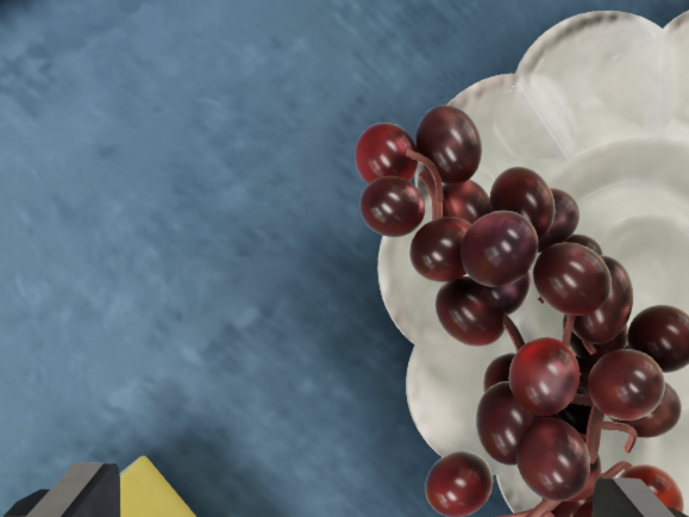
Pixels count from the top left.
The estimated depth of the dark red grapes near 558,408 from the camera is 20.9 cm.
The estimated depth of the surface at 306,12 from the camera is 28.1 cm.
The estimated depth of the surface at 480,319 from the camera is 22.0 cm.
